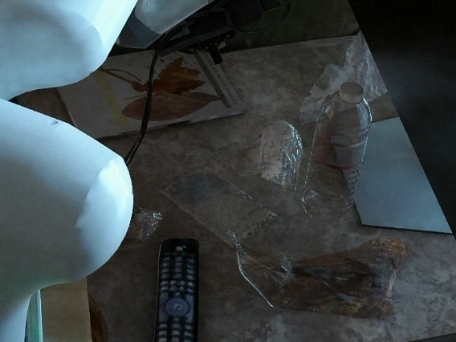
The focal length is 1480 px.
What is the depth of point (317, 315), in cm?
172.3
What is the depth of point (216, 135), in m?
1.94
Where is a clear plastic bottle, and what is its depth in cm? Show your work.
Pixel: (337, 131)
Edges: (310, 151), (363, 163)
Size in the image = sqrt((363 - 310)**2 + (163 - 151)**2) = 54 px
True size ~ 6.6 cm
Distance = focal length * true size / size in the image = 1480 * 6.6 / 54 = 180.9 cm
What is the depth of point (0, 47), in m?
1.06
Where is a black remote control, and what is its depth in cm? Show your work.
Pixel: (176, 266)
Edges: (157, 289), (199, 291)
Size in the image = sqrt((199 - 157)**2 + (291 - 289)**2) = 42 px
True size ~ 4.7 cm
Distance = focal length * true size / size in the image = 1480 * 4.7 / 42 = 165.6 cm
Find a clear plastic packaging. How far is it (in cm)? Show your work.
Pixel: (266, 155)
Edges: (260, 178), (280, 120)
Size in the image = sqrt((280 - 260)**2 + (178 - 120)**2) = 61 px
True size ~ 7.7 cm
Distance = focal length * true size / size in the image = 1480 * 7.7 / 61 = 186.8 cm
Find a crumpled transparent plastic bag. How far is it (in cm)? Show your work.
Pixel: (361, 295)
Edges: (240, 271), (394, 280)
Size in the image = sqrt((394 - 240)**2 + (280 - 271)**2) = 154 px
True size ~ 18.4 cm
Distance = focal length * true size / size in the image = 1480 * 18.4 / 154 = 176.8 cm
